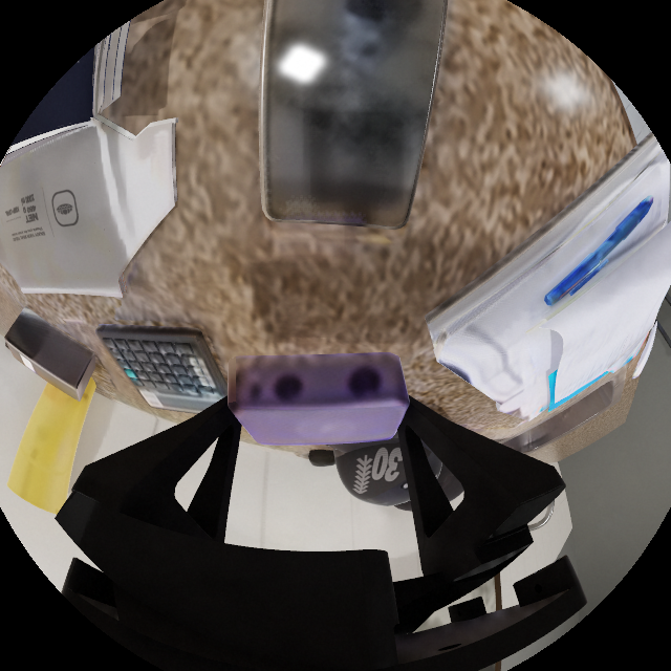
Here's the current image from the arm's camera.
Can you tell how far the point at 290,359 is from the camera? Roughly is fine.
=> Approx. 10cm.
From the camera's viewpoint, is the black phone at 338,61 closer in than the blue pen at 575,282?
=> Yes.
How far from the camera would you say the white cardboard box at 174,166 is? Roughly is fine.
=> Approx. 10cm.
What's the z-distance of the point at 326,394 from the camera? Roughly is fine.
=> Approx. 9cm.
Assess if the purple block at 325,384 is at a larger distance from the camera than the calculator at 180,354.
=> No.
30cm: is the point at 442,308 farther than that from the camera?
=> No.
